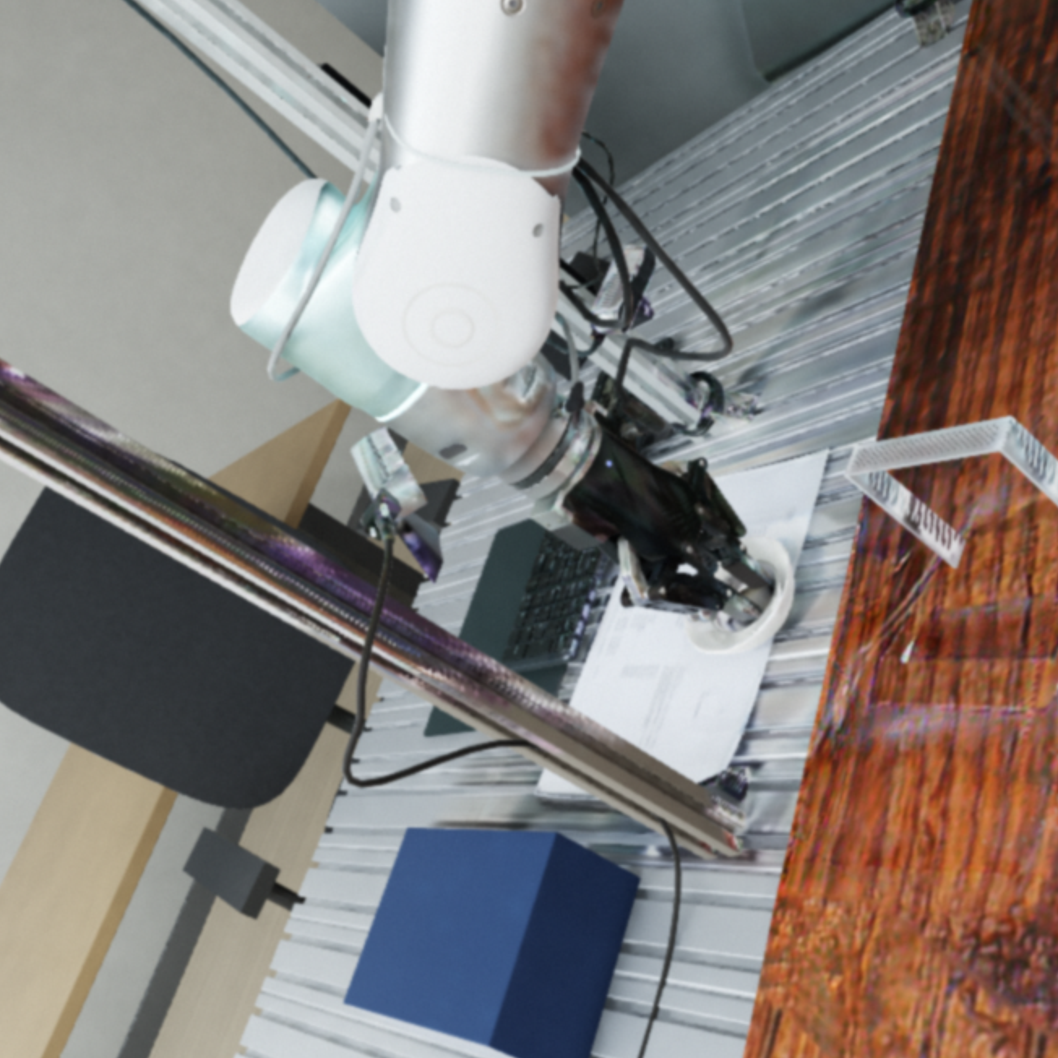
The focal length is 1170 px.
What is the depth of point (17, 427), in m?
0.542
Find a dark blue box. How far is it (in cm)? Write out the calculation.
Position in the image: (464, 946)
Opposite edges: (460, 1048), (528, 831)
Size in pixels = √((528 − 460)² + (1048 − 831)²) = 227 px
Physical size ≈ 15.8 cm
Distance = focal length × physical size / size in pixels = 1170 × 15.8 / 227 = 81.4 cm
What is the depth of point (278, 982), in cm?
120.9
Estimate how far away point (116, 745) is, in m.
1.783
